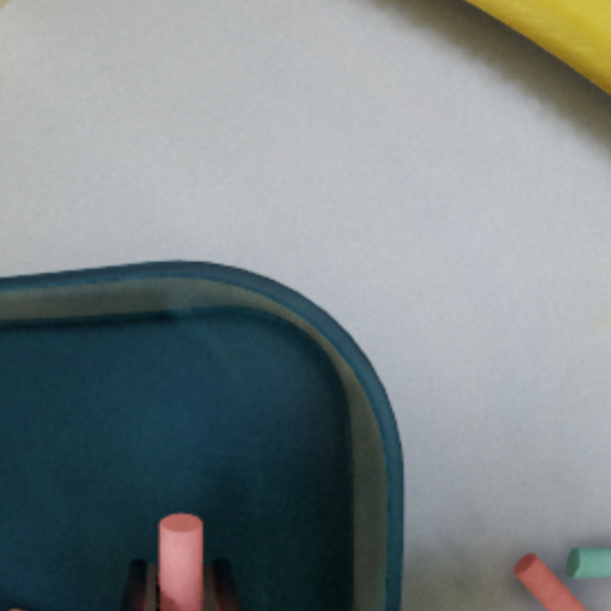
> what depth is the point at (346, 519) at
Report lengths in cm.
I'd estimate 17.1 cm.
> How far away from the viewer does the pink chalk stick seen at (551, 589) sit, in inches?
I'd estimate 6.3 in.
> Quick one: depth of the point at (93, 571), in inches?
Its depth is about 7.2 in.
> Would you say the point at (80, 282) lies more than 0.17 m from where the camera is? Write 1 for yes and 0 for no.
0
